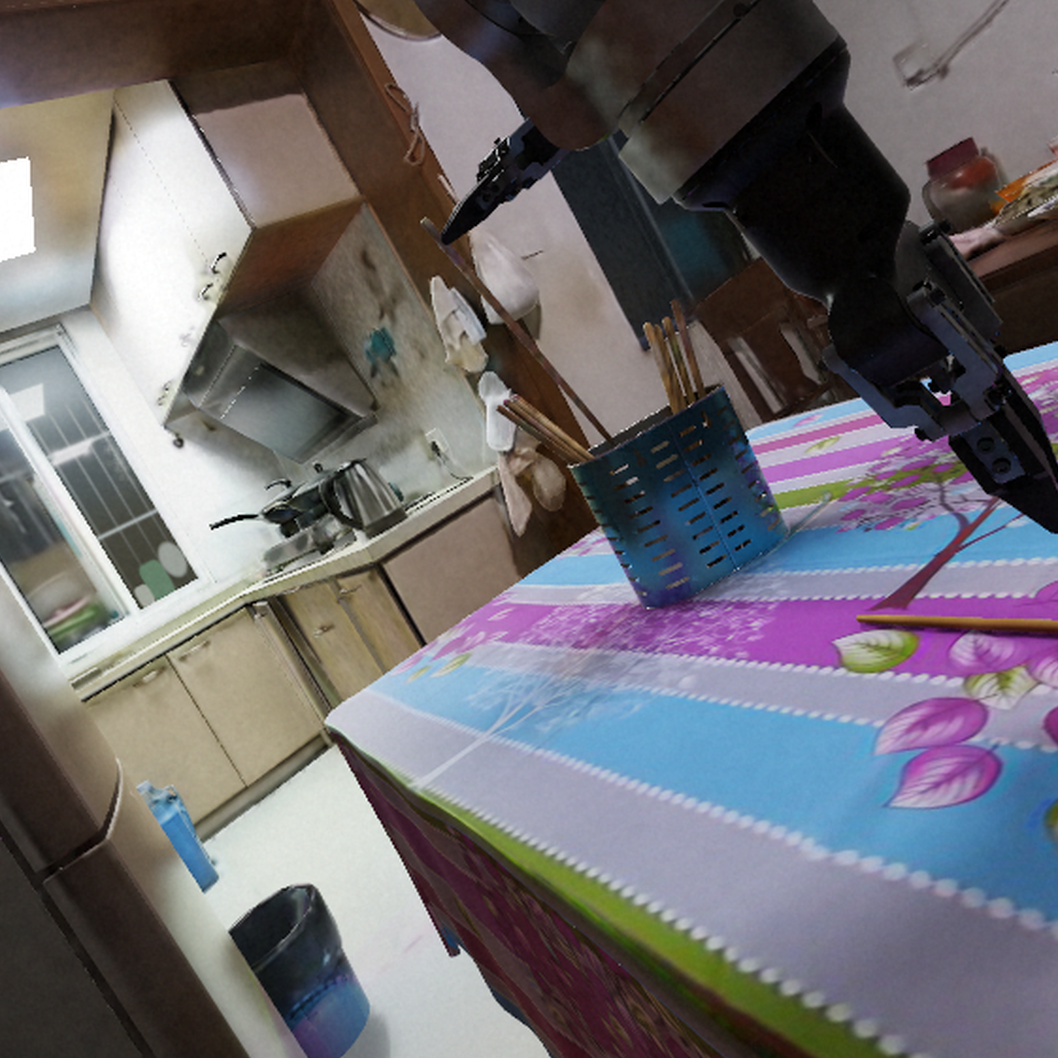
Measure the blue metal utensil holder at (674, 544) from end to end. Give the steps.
True size ≈ 16.2 cm
Edge pixels: (642, 418), (725, 578)
Apparent size = √((725 - 642)² + (578 - 418)²) = 180 px
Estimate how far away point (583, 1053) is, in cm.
48.4
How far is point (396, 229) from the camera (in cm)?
204.3
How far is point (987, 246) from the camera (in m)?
1.49
